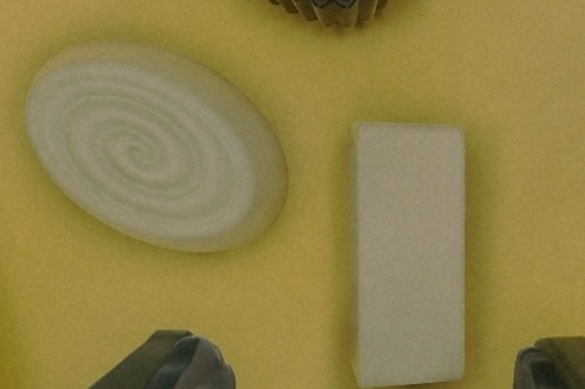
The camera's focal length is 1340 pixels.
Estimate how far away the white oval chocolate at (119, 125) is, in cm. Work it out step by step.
Real span: about 3.9 cm
Edges: (32, 82), (282, 207)
Span in pixels = sqrt((282 - 32)^2 + (207 - 82)^2) = 280 px
Depth = focal length * real span / span in pixels = 1340 * 3.9 / 280 = 18.7 cm
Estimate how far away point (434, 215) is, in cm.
17.8
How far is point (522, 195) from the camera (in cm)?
19.7
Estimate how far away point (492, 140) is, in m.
0.20
